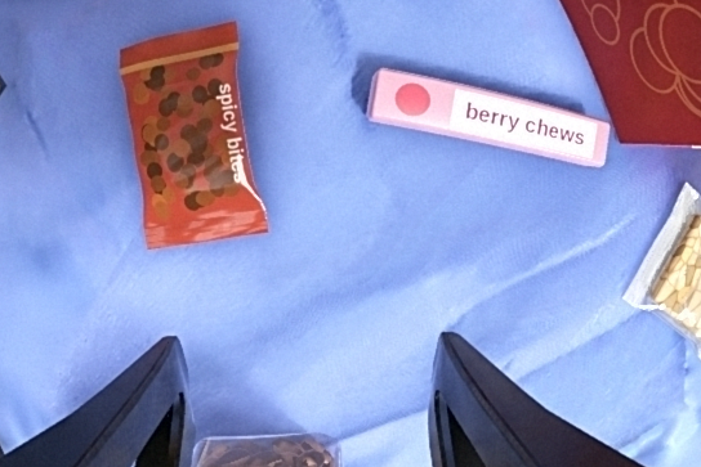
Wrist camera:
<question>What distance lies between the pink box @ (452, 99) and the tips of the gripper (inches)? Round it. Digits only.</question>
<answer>5</answer>
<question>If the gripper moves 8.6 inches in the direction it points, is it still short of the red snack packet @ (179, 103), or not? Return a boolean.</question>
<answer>False</answer>
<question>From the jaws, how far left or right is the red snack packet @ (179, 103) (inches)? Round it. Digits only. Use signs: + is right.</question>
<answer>-2</answer>
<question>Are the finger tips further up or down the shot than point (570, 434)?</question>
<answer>Up</answer>
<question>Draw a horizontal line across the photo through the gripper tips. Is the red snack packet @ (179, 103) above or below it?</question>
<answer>Above</answer>
